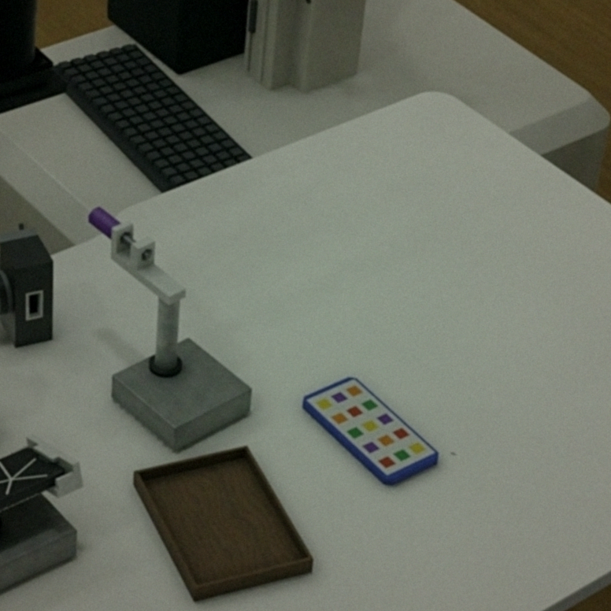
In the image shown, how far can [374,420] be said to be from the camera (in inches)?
70.10

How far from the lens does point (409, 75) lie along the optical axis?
9.316ft

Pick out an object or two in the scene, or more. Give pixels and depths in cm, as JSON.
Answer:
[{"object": "tall stand", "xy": [196, 383], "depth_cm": 177.1}, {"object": "tray", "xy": [238, 531], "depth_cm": 167.2}]

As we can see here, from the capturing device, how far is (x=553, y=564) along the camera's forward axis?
167.9 cm

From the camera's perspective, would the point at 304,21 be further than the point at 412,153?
Yes

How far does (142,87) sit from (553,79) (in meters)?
0.558

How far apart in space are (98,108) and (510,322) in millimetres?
931

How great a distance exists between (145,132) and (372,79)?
0.346 m

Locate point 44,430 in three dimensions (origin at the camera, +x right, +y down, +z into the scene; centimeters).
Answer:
(-21.4, 10.2, 175.1)

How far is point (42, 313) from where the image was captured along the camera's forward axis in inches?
71.52

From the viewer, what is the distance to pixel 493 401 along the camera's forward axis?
71.91 inches

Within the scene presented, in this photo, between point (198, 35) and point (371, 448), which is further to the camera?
point (198, 35)

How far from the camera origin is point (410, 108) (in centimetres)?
217.4

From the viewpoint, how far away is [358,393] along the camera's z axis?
1805 millimetres

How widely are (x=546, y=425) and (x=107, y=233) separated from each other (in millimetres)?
404

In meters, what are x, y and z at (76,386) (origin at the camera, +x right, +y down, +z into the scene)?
(-0.192, 0.068, 1.797)

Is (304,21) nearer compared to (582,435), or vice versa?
(582,435)

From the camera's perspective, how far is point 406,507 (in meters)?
1.716
